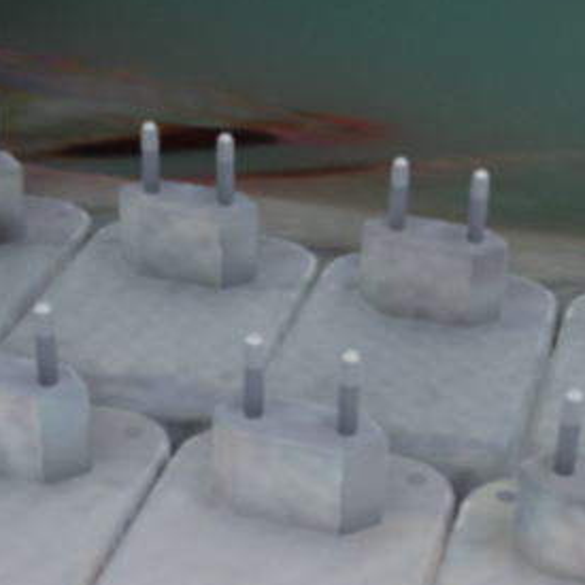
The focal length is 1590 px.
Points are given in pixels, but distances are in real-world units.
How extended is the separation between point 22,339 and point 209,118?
0.19 metres

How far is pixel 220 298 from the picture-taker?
385mm

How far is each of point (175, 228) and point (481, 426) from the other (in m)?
0.09

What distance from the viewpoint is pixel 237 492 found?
1.017ft

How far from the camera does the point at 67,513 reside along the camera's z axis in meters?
0.31

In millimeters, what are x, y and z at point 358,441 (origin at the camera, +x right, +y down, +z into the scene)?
(12, 28, 301)

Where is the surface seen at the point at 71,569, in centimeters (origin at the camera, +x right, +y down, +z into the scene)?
(-4.1, 5.2, 29.8)

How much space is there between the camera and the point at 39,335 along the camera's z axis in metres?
0.31

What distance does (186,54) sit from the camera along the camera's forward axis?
0.59 metres

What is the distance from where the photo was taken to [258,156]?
515 mm

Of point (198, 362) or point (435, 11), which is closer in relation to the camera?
point (198, 362)

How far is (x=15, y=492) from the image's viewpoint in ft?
1.04

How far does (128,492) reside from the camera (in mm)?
319

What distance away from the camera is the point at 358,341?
0.37 metres

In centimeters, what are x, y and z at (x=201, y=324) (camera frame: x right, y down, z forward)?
(-2.1, 0.8, 37.5)

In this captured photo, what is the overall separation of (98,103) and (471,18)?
0.16 metres

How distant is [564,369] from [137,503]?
0.347 feet

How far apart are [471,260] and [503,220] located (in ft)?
0.38

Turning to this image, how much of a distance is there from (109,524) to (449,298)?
0.11 metres
